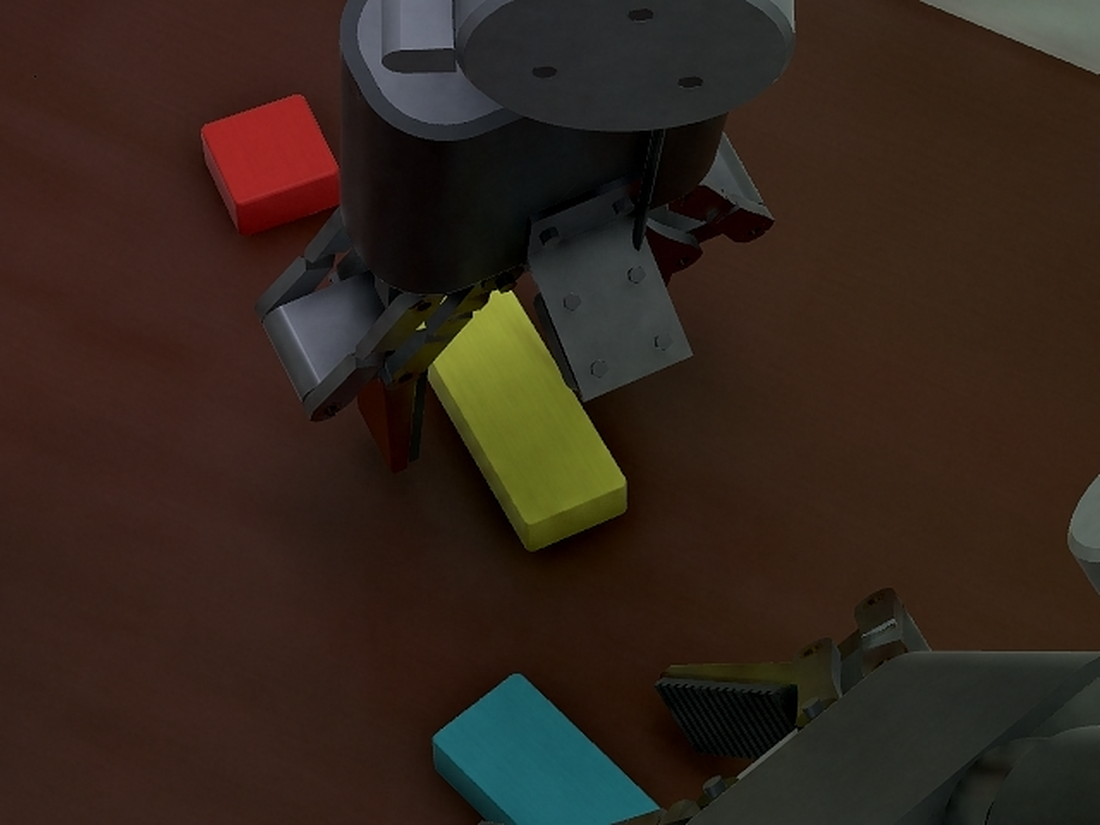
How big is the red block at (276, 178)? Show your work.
Actual size ≈ 3.3 cm
Endpoints: (253, 108), (291, 221)
Size in the image = √((291 − 253)² + (221 − 108)²) = 119 px
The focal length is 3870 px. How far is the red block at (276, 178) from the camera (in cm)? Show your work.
Depth = focal length × actual size / size in the image = 3870 × 3.3 / 119 = 107.3 cm
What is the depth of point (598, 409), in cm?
100.3
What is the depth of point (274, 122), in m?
1.04
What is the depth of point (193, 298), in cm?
102.6
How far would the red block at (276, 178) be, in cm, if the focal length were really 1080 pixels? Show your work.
Depth = focal length × actual size / size in the image = 1080 × 3.3 / 119 = 29.9 cm
